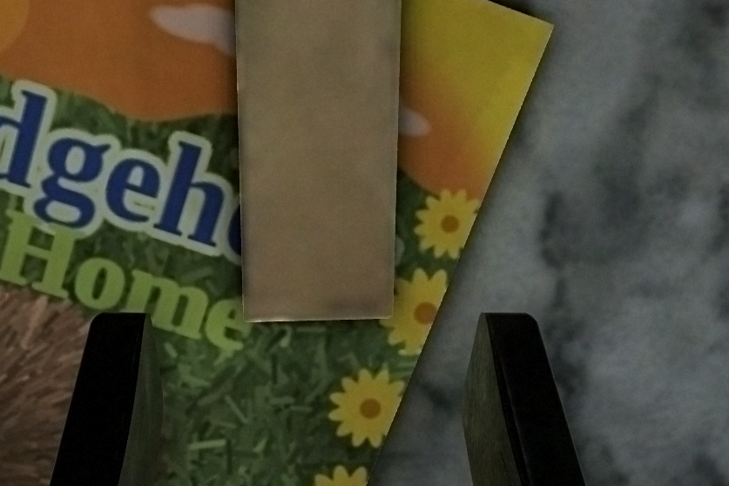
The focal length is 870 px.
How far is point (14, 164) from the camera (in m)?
0.150
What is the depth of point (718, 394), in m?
0.172
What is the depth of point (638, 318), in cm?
16.7
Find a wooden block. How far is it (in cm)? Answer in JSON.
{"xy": [347, 10], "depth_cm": 12.8}
